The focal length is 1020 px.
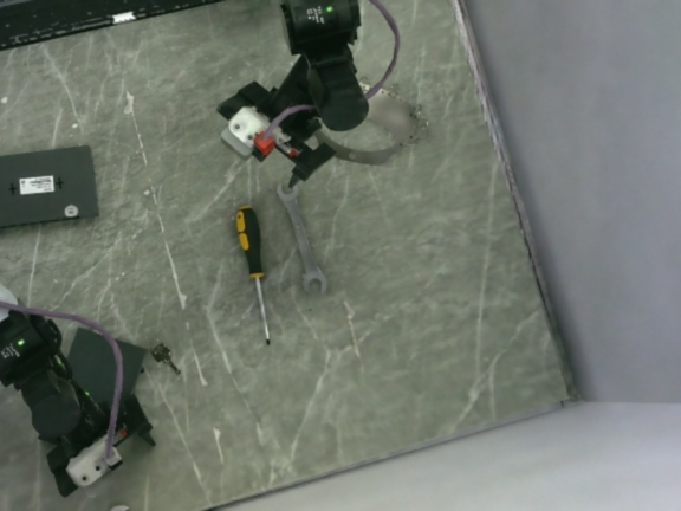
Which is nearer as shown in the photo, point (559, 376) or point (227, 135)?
point (227, 135)

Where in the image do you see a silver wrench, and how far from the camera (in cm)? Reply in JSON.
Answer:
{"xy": [306, 258], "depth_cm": 146.0}

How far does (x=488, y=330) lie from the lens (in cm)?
147.1

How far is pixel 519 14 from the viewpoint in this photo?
1.35 metres

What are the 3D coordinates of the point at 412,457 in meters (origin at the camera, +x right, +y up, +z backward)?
(0.099, -0.278, -1.402)

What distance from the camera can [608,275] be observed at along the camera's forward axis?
4.183 feet

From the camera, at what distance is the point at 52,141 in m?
1.46

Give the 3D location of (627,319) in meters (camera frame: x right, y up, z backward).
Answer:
(0.353, -0.079, -1.250)

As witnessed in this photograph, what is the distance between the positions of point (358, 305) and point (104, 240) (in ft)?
1.23

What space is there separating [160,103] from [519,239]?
563 millimetres

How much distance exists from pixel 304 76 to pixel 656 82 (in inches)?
15.90

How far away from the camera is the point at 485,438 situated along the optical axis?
1380 millimetres

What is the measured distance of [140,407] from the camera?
4.336 feet

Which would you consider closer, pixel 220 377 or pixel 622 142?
pixel 622 142

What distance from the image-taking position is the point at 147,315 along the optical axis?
143.5cm

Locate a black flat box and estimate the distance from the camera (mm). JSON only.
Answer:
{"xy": [39, 198], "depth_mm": 1423}

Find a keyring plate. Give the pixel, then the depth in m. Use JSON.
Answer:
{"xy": [386, 114], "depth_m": 1.505}

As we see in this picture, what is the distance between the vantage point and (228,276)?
1.45 meters

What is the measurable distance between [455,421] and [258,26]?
2.126 feet

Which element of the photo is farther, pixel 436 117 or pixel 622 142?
pixel 436 117
